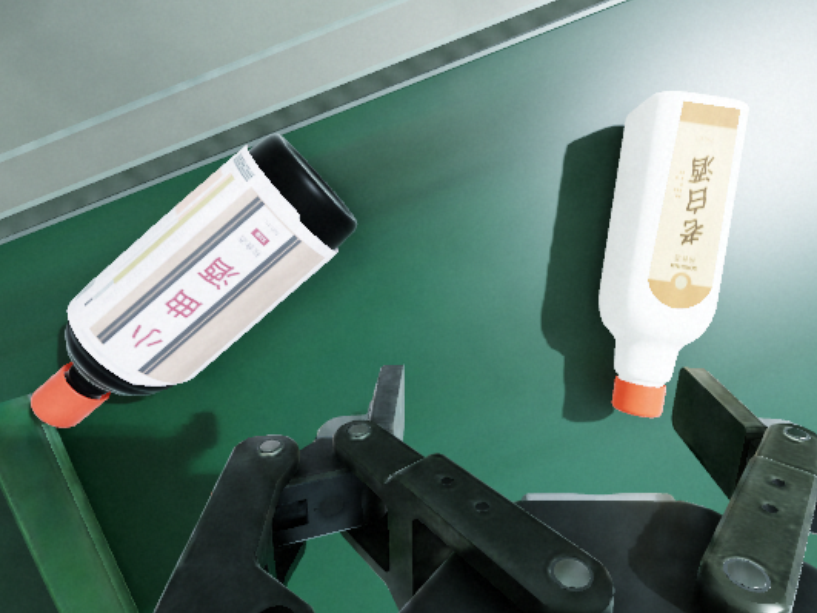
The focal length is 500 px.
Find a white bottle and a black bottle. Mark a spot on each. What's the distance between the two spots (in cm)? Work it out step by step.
White bottle: pixel (654, 224), depth ≈ 27.0 cm
Black bottle: pixel (159, 334), depth ≈ 25.6 cm
Offset in the image plane ≈ 26.6 cm
Depth offset = 27.0 − 25.6 = 1.4 cm
Straight-line distance = √(offset in the image plane² + depth offset²) = √(26.6² + 1.4²) = 26.6 cm
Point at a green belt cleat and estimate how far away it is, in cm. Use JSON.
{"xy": [43, 507], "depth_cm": 31.0}
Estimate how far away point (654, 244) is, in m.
0.270
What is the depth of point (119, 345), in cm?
25.3
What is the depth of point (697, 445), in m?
0.146
